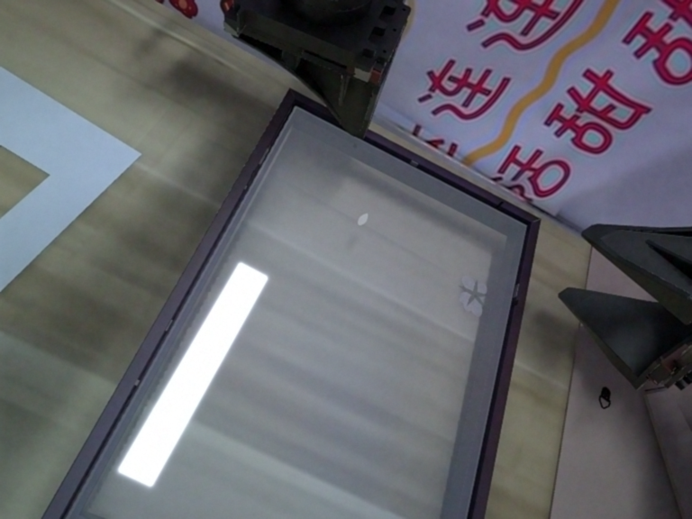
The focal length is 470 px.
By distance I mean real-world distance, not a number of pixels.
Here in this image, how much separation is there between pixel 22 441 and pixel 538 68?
0.43 metres

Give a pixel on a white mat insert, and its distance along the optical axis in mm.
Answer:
(82, 163), 331 mm

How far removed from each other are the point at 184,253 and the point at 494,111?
29.2 cm

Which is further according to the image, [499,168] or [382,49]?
[499,168]

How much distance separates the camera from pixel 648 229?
29.0 cm

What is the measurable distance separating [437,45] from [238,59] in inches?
6.94

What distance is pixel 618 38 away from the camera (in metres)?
0.34

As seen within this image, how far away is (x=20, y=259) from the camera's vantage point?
0.954 feet

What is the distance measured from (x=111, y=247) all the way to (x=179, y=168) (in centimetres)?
8.0

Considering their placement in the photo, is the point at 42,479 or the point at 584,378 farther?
the point at 584,378

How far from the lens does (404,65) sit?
399mm

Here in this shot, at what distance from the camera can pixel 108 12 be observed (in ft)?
1.30

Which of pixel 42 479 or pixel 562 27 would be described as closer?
pixel 42 479

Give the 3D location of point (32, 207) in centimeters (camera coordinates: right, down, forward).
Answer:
(-20.4, -3.4, 30.7)

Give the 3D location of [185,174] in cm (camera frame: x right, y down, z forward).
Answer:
(-12.1, -6.4, 35.6)

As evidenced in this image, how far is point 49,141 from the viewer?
1.082 feet

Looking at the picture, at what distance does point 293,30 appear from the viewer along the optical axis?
26.1 centimetres

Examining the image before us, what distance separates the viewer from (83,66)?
0.37 m
